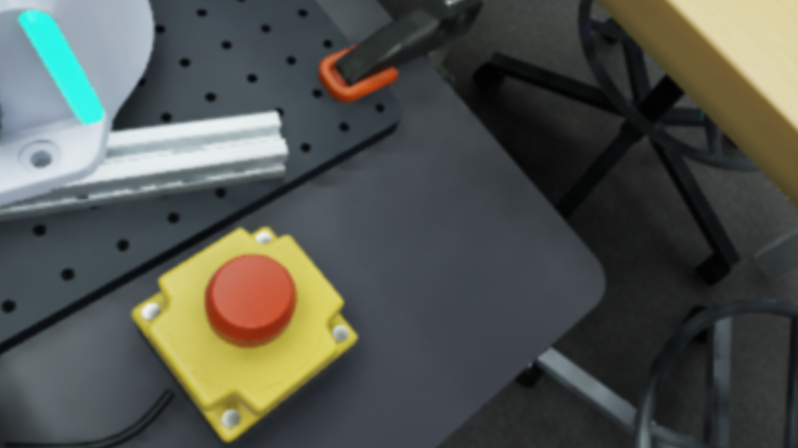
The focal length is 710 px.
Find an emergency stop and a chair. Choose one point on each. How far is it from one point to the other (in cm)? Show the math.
Emergency stop: at (268, 302), depth ~ 26.3 cm
Chair: at (656, 115), depth ~ 139.5 cm
Difference across the image ~ 50.6 cm
Depth difference = 139.5 - 26.3 = 113.2 cm
Total distance = sqrt(difference across the image**2 + depth difference**2) = sqrt(50.6**2 + 113.2**2) = 124.0 cm
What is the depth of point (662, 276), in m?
1.441
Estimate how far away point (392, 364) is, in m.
0.351
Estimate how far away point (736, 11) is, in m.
0.321
